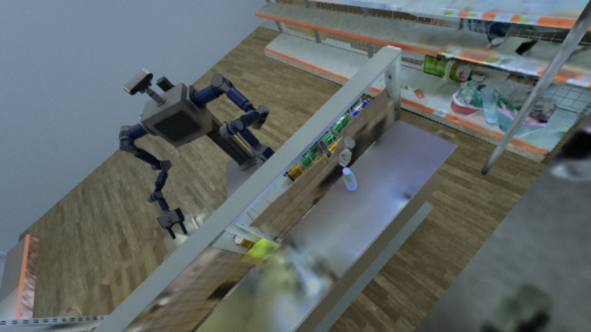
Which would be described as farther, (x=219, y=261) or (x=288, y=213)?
(x=288, y=213)

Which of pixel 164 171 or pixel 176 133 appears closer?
pixel 176 133

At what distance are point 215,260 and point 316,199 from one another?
52.1cm

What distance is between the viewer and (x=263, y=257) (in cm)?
99.6

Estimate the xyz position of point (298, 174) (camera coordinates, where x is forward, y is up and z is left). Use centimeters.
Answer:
(117.2, -4.2, -1.4)

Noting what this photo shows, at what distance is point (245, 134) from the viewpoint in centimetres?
94.1

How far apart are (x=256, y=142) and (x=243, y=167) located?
125.8cm

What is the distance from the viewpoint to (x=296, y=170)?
3.838 ft

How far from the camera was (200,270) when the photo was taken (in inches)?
31.38

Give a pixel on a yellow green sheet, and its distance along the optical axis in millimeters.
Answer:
[261,250], 937 millimeters

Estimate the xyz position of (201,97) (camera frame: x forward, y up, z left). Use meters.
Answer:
(1.301, 0.395, 0.546)

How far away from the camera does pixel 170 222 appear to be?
150.0 centimetres

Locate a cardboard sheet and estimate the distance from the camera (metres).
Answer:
(302,192), 0.987 metres

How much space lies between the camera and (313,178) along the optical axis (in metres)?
0.983

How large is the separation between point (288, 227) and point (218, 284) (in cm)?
38.3

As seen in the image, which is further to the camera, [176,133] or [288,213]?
[176,133]

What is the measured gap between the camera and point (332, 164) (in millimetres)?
1022

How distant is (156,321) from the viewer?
0.797 metres

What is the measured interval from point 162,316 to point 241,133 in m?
0.733
